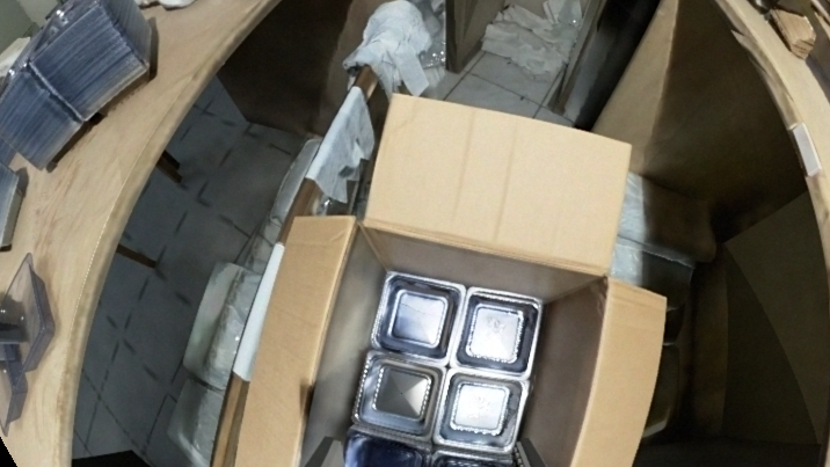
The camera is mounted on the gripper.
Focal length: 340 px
Along its own axes, the gripper should go toward pixel (589, 443) by 14 centimetres right and 9 centimetres down.
The remaining forward travel before the fingers are even with the clear tray at (505, 344) is 29 centimetres.
For alignment with the clear tray at (505, 344), the direction of travel is right.
Measured from the fingertips, pixel (286, 400) is 19 centimetres away.
